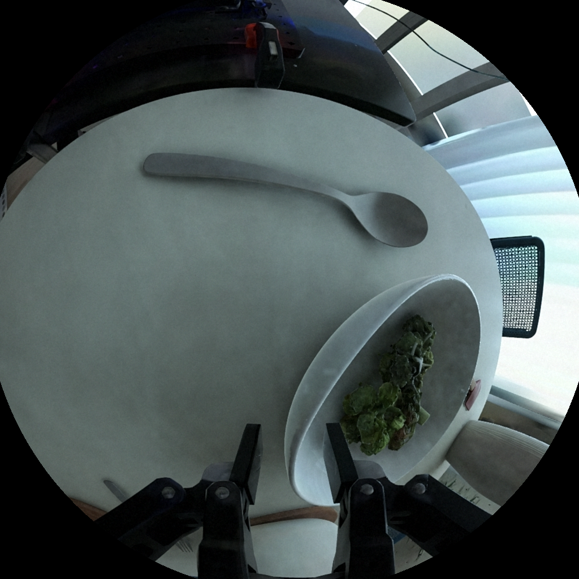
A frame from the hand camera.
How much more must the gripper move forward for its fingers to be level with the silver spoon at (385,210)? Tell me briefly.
Roughly 5.7 centimetres ahead of the tips.
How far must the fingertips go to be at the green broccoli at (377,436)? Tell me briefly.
roughly 6.1 centimetres
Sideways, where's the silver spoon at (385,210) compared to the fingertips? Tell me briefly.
6.8 centimetres right, more or less.
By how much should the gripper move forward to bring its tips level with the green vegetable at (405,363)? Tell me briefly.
Still 1.4 centimetres.
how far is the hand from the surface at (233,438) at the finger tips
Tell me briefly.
Approximately 5.8 centimetres.
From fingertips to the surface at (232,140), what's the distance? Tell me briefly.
16.6 centimetres away.
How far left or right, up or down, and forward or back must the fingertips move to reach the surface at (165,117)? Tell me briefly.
7.8 centimetres left, 18.0 centimetres up and 1.2 centimetres forward from the fingertips.
